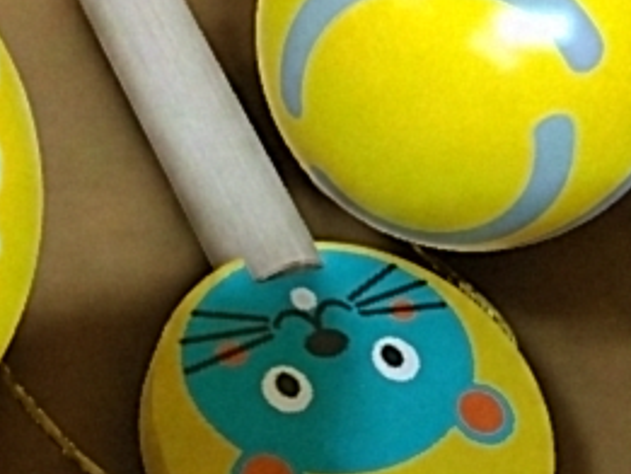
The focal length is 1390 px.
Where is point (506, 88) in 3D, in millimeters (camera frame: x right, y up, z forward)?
(22, 17, 161)

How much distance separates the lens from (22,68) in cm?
20.3

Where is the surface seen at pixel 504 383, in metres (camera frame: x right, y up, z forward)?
(0.024, -0.019, 0.176)

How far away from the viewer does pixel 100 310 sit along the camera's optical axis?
17.9 centimetres

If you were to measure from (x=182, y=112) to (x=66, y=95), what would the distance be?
0.024m

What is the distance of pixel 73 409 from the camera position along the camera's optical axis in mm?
169

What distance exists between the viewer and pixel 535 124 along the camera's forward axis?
0.536 ft

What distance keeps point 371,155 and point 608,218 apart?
6.0 centimetres

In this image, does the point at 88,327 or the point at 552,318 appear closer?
the point at 88,327

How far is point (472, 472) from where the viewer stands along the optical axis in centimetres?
16.7

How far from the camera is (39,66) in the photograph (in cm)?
20.4

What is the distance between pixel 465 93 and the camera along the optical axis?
0.162 meters

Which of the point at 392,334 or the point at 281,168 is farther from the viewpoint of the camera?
the point at 281,168

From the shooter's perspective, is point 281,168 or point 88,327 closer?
point 88,327

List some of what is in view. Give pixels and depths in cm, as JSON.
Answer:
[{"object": "yellow ball", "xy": [460, 1], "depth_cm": 16.0}]

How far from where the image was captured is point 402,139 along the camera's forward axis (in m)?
0.167

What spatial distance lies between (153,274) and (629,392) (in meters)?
0.068

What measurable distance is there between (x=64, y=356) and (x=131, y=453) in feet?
0.051
